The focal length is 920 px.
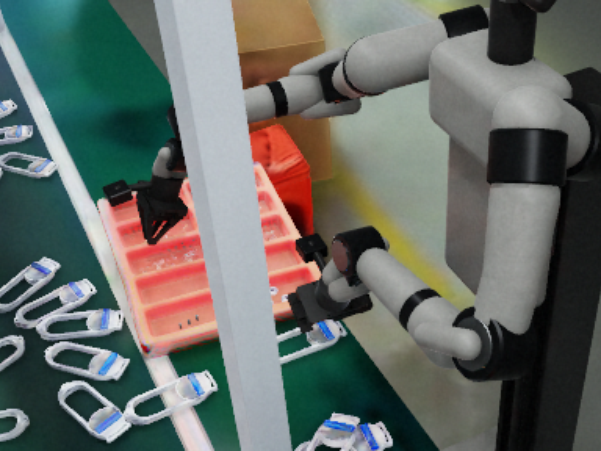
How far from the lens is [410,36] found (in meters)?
1.33

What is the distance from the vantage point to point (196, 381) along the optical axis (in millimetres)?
1488

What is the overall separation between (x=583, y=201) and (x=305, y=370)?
0.51 meters

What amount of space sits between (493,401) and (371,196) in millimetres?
963

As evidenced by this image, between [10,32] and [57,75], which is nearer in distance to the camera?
[57,75]

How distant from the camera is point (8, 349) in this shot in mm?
1598

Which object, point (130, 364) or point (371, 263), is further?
point (130, 364)

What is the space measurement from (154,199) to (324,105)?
1.133 feet

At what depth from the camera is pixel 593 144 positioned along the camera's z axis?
108.5 centimetres

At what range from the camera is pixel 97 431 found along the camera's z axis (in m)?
1.42

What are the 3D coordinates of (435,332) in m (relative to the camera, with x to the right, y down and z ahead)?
(0.162, 0.128, 1.107)

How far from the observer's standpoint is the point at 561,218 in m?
1.39

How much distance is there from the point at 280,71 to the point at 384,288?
1855 mm

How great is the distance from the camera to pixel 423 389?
2.50 m

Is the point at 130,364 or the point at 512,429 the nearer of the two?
the point at 130,364

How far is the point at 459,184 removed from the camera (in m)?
1.38

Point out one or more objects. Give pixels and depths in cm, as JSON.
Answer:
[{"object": "buckle", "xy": [75, 293], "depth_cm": 167.8}, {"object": "grey metal post", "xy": [254, 403], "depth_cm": 81.3}]

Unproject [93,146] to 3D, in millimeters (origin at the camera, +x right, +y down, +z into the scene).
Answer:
(-472, -180, 2087)
